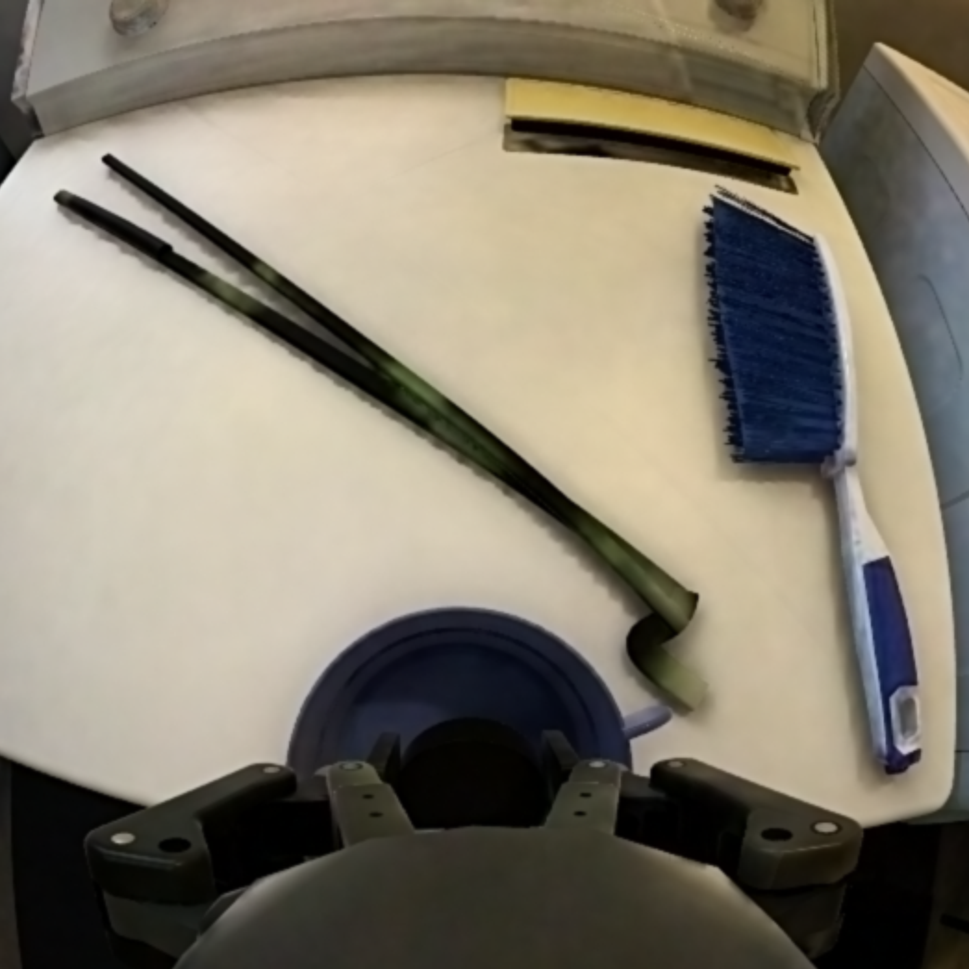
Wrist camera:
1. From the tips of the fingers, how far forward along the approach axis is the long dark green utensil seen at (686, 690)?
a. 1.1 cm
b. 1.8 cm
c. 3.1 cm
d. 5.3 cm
c
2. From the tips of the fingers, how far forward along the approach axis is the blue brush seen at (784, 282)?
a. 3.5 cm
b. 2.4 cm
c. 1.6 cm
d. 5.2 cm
d
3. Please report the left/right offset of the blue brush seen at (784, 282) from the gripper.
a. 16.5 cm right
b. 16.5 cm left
a
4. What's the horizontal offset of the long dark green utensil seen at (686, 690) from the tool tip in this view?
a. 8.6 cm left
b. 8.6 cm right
b
